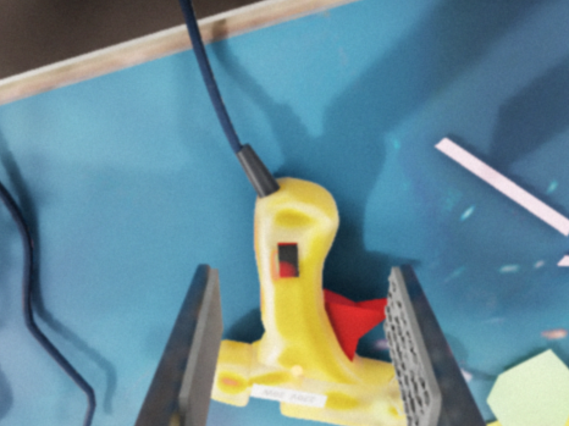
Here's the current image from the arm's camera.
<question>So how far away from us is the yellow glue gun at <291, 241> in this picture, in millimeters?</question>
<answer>170 millimeters.</answer>
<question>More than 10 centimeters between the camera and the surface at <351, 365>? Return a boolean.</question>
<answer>True</answer>
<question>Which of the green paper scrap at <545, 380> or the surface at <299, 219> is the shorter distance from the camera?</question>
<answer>The surface at <299, 219>.</answer>
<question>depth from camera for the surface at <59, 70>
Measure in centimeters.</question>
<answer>16.9 centimeters.</answer>
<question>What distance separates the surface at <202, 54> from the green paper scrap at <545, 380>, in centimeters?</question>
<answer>21.0 centimeters.</answer>
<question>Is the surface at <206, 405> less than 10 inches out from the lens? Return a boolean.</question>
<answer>True</answer>
